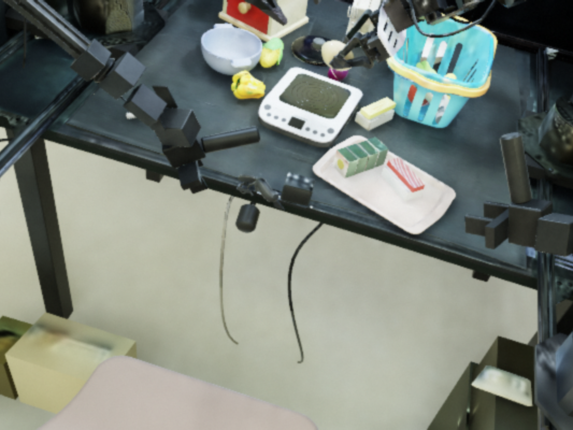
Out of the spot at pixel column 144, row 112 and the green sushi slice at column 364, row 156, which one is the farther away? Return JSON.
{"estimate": "green sushi slice at column 364, row 156"}
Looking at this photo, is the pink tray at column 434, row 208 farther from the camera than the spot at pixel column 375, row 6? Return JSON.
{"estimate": false}
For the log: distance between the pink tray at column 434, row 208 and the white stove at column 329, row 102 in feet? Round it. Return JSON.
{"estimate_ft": 1}
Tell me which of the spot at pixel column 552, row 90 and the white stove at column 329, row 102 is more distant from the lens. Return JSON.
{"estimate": "spot at pixel column 552, row 90"}
